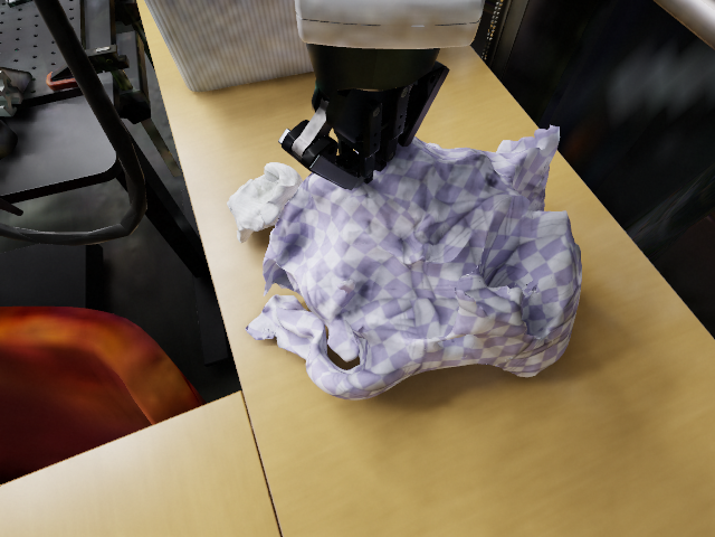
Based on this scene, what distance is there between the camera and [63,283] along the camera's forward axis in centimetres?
115.7

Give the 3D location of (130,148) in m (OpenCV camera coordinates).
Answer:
(-0.061, -0.032, 0.114)

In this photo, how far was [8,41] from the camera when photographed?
61.5 centimetres

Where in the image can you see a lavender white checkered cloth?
[454, 279]

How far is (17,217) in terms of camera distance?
4.626ft

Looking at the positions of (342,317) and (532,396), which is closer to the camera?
(342,317)

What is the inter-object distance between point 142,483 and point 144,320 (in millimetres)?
972

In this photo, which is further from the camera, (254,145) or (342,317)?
(254,145)

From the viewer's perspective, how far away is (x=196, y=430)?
0.391 metres

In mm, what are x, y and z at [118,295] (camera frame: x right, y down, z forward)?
(-723, 83, 1275)

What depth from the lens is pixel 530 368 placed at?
371 millimetres

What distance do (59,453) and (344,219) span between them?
25.18 inches

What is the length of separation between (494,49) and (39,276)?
1.263m

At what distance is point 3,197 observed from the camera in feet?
1.645

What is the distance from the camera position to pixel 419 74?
223 mm

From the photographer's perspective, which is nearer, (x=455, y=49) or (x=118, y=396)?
(x=118, y=396)

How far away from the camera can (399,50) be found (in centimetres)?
20.5

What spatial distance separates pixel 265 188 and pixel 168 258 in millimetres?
1005
